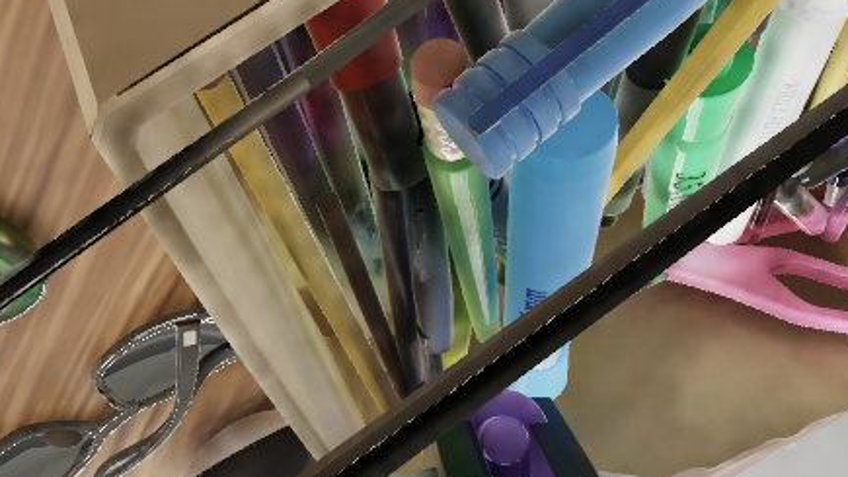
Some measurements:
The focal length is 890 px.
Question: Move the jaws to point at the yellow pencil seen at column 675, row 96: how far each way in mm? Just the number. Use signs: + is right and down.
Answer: +43, -62

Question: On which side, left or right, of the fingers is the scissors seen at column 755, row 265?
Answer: right

